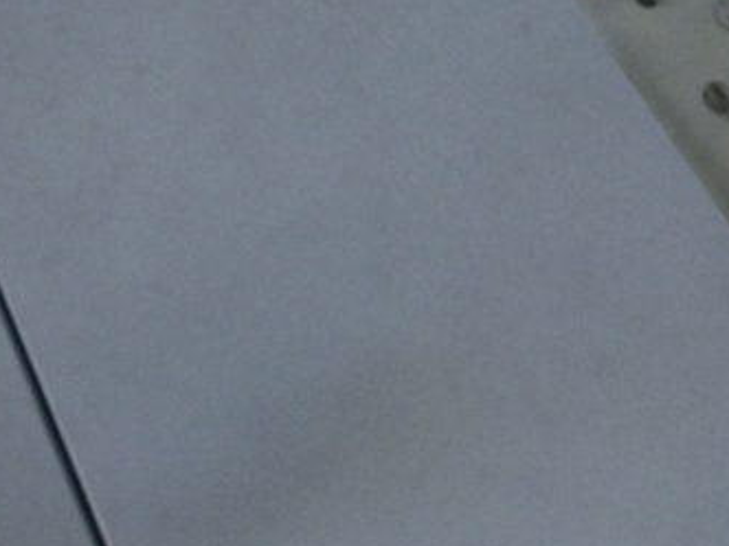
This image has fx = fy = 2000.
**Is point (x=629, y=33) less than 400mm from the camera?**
Yes.

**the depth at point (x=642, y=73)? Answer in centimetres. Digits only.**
26.5

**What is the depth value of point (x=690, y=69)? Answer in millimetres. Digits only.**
262

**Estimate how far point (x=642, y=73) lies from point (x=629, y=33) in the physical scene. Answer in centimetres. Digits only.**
0.6

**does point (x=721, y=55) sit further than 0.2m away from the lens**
Yes.

